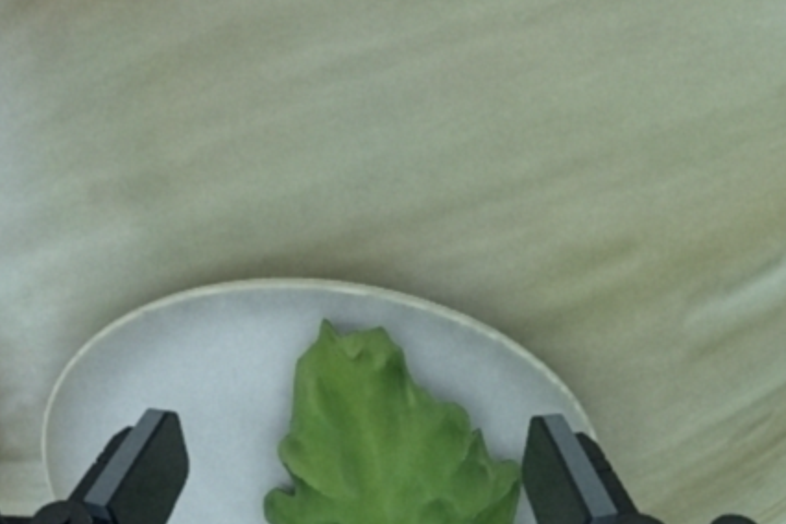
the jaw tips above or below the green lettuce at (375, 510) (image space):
above
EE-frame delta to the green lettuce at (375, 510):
right: 0.005 m / down: 0.055 m / forward: 0.025 m
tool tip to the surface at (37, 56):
0.159 m
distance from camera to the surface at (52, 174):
0.146 m
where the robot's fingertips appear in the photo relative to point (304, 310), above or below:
below
